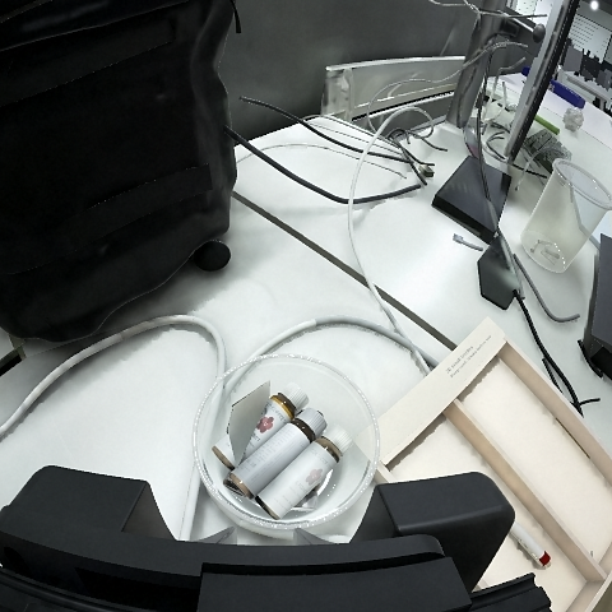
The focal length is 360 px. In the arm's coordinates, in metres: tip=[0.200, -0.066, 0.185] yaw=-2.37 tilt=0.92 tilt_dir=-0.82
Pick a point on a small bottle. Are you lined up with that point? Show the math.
Small bottle: pixel (270, 422)
Going straight down, the gripper lands at: (261, 540)
Gap right in the picture ≈ 0.005 m
Gap up in the picture ≈ 0.081 m
Picture right, in the arm's axes = (cos(yaw), sin(yaw)) = (cos(-2.37), sin(-2.37)) = (-0.717, -0.697)
Picture up, in the arm's axes = (-sin(yaw), cos(yaw)) = (0.697, -0.717)
Move = gap right * picture right + gap up * picture up = 0.005 * (-0.717, -0.697) + 0.081 * (0.697, -0.717) = (0.053, -0.062) m
Target = tip + move = (0.200, -0.066) + (0.053, -0.062) = (0.253, -0.128) m
Length of the move = sqrt(0.053^2 + (-0.062)^2) = 0.082 m
Lined up (within 0.02 m)? 0.082 >= 0.02, so no
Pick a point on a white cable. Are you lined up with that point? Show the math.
White cable: pixel (219, 372)
Going straight down, the gripper lands at: (261, 540)
Gap right in the picture ≈ -0.037 m
Gap up in the picture ≈ 0.131 m
Picture right, in the arm's axes = (cos(yaw), sin(yaw)) = (cos(-2.37), sin(-2.37)) = (-0.717, -0.697)
Picture up, in the arm's axes = (-sin(yaw), cos(yaw)) = (0.697, -0.717)
Move = gap right * picture right + gap up * picture up = -0.037 * (-0.717, -0.697) + 0.131 * (0.697, -0.717) = (0.118, -0.068) m
Target = tip + move = (0.200, -0.066) + (0.118, -0.068) = (0.318, -0.134) m
Length of the move = sqrt(0.118^2 + (-0.068)^2) = 0.136 m
Lined up (within 0.02 m)? 0.136 >= 0.02, so no
